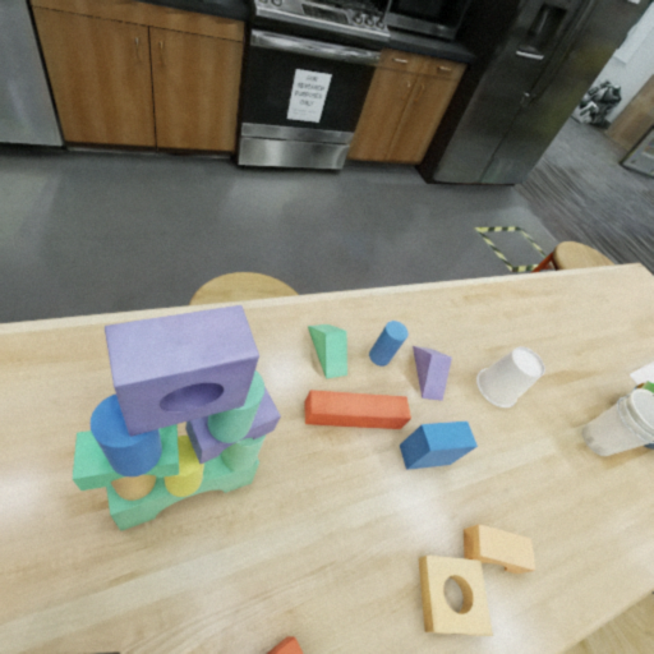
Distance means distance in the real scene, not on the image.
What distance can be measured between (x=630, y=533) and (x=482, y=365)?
1.072 feet

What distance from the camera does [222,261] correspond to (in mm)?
2049

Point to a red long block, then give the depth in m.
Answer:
(369, 414), 0.568 m

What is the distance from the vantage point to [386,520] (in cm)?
52.3

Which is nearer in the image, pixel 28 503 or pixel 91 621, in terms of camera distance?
pixel 91 621

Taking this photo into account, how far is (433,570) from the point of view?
48.0 cm

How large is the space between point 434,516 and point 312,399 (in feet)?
0.76

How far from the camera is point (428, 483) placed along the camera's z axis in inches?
22.45

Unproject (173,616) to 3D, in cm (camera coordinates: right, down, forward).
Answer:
(-15.8, 29.7, 40.9)

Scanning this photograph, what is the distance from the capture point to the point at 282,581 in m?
0.45

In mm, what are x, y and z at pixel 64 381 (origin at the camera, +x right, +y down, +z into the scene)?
(-344, 71, 522)

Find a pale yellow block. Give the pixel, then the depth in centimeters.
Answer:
(474,598), 47.2 centimeters

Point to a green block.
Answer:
(331, 342)

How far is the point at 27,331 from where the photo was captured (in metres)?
0.55

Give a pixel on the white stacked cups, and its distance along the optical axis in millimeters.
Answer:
(597, 436), 669 millimeters

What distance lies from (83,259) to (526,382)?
75.08 inches

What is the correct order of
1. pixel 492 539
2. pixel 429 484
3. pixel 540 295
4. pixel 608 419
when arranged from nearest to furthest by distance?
pixel 492 539 → pixel 429 484 → pixel 608 419 → pixel 540 295

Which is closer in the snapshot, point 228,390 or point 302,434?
point 228,390

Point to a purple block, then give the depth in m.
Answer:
(151, 377), 0.201 m

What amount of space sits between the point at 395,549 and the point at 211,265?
175.4 cm

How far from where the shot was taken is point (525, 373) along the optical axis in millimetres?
627

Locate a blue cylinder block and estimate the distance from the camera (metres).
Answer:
[134,454], 0.266 metres

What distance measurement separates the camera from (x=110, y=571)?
1.369 feet
